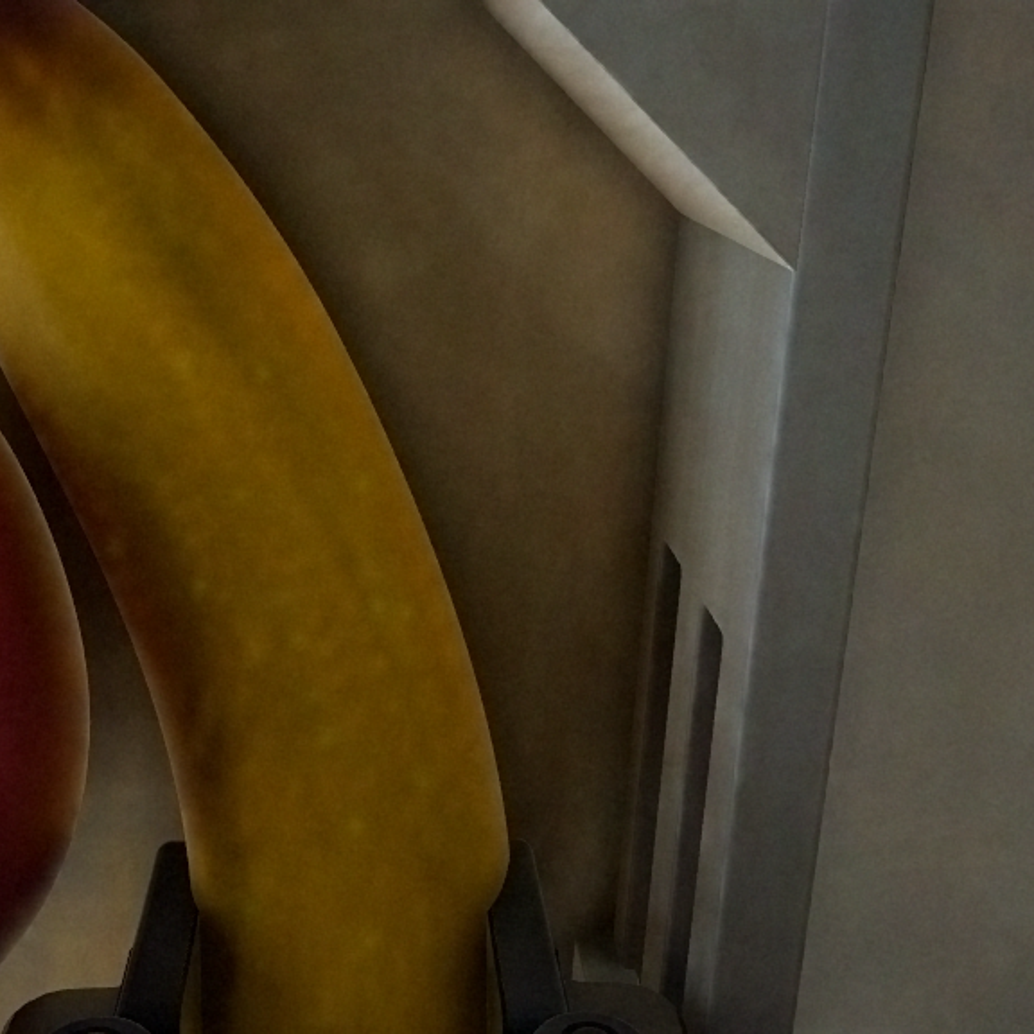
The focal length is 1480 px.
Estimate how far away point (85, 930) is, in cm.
20.2
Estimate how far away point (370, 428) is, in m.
0.156
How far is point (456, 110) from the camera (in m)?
0.169
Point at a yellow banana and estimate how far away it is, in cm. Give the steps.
Location: (295, 580)
Edge pixels: (92, 549), (391, 447)
Apparent span = √((391 − 92)² + (549 − 447)²) = 316 px
Real span ≈ 3.3 cm
Distance from the camera = focal length × real span / apparent span = 1480 × 3.3 / 316 = 15.5 cm
